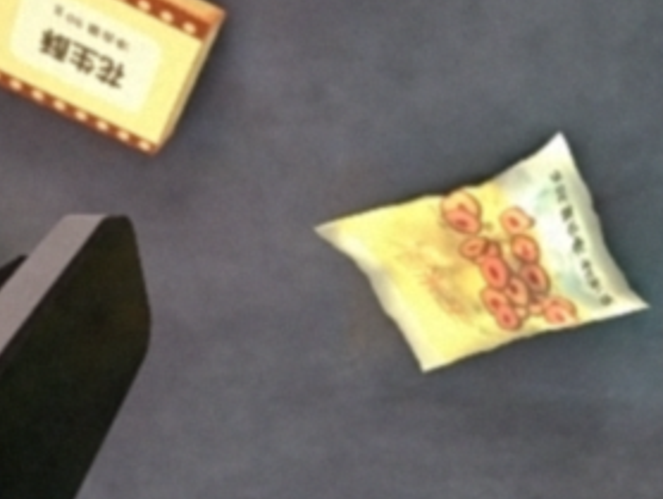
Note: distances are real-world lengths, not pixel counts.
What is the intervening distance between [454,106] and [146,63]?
11.7cm

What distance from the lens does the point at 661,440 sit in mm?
363

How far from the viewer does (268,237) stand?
1.092 ft

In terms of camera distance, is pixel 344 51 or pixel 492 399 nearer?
pixel 344 51

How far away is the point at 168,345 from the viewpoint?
37.9cm

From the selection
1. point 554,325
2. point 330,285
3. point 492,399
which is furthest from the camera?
point 492,399

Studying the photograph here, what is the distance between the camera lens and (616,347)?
335 millimetres

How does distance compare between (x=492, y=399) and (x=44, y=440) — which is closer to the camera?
(x=44, y=440)

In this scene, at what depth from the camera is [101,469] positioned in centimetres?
43.9

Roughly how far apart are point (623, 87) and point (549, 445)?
0.642 ft

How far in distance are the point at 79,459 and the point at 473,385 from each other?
0.29 metres

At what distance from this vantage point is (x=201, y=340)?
0.37m

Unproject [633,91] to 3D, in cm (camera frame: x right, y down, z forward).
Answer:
(11.7, -6.1, 26.5)

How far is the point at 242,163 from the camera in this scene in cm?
31.3

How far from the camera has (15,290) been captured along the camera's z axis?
0.270 feet

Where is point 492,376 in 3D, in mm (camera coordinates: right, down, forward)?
(79, 60, 357)

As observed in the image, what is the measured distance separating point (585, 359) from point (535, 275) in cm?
7.0
